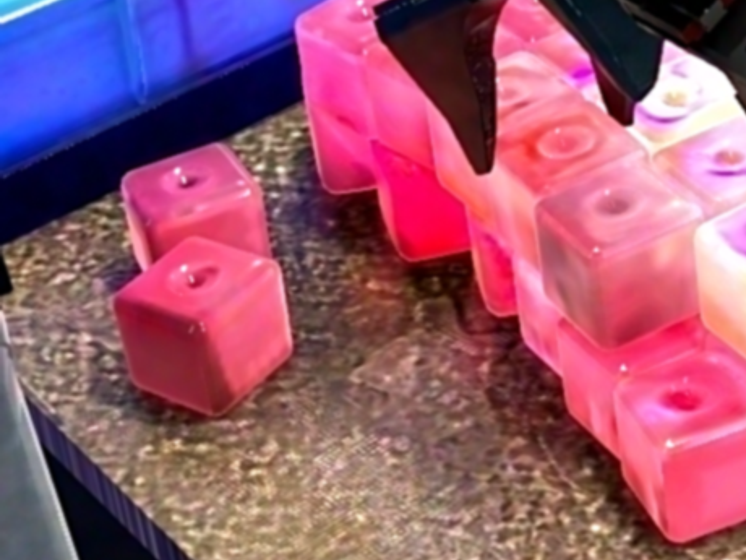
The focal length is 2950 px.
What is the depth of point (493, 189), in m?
1.324
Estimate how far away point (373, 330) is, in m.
1.390
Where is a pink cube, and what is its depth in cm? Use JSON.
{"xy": [197, 348], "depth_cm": 131.9}
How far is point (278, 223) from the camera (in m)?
1.474
